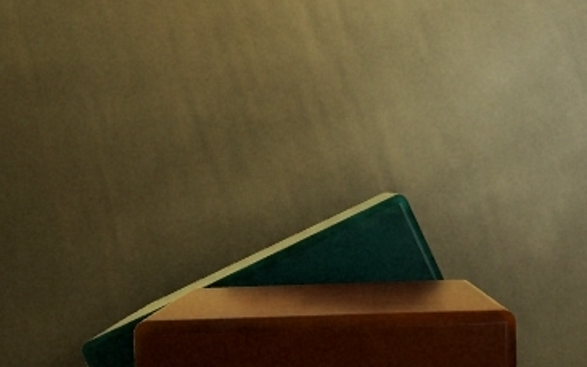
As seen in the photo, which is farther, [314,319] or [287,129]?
[287,129]

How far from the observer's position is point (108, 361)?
5.71 inches

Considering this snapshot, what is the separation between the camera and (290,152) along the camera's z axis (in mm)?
195

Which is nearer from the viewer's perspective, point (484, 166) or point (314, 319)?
point (314, 319)

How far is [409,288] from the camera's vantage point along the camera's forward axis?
0.131 m

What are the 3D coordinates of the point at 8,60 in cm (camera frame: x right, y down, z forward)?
(-5.3, -2.3, 19.8)

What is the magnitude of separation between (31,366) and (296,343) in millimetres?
106

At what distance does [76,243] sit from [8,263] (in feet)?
0.043

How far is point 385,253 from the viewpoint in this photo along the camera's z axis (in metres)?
0.144

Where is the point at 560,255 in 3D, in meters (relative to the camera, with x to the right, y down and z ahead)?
(0.050, 0.013, 0.193)

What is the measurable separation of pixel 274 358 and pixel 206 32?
103 mm

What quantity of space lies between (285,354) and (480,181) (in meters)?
0.097

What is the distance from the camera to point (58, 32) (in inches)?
7.76

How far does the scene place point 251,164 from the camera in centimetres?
19.5

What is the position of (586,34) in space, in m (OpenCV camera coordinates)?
(0.055, -0.028, 0.193)

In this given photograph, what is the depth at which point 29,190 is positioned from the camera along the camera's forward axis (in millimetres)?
197

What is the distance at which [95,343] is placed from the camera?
0.145 m

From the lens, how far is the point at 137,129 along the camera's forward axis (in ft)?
0.644
